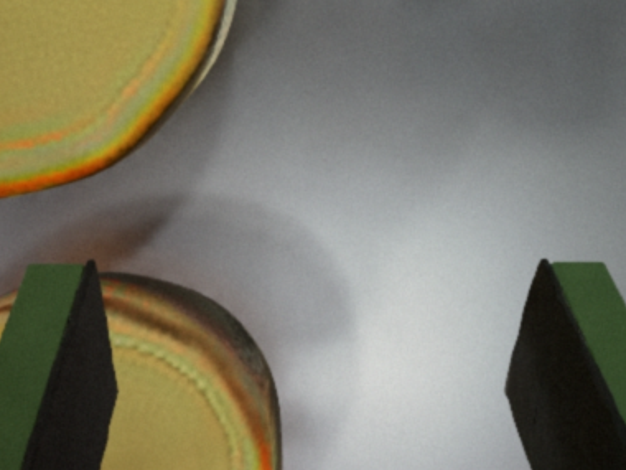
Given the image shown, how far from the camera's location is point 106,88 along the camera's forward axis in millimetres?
162

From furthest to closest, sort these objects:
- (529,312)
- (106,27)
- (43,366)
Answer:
(106,27), (529,312), (43,366)

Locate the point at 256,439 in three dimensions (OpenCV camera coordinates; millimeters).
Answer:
(-12, 43, 178)

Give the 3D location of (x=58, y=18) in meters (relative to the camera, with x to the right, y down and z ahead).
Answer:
(-0.049, -0.041, 0.159)

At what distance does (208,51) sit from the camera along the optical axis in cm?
16.3

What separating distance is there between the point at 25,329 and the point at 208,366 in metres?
0.080

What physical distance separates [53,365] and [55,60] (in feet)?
0.282

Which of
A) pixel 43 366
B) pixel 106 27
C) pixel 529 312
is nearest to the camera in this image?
pixel 43 366

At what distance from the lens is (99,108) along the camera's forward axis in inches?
6.42

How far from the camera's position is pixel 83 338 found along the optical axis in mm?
101

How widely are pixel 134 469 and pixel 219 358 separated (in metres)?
0.031

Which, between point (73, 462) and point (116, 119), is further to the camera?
point (116, 119)

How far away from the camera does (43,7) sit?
0.158m

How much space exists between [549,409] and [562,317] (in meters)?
0.012

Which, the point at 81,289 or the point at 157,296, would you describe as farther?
the point at 157,296

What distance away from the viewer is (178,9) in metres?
0.160

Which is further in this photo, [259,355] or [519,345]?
[259,355]

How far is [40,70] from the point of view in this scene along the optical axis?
161 mm

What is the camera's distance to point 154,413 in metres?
0.177

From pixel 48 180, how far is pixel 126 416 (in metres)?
0.052

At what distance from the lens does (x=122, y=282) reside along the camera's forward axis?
0.183 meters

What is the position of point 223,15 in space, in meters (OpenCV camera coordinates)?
(-0.018, -0.043, 0.164)
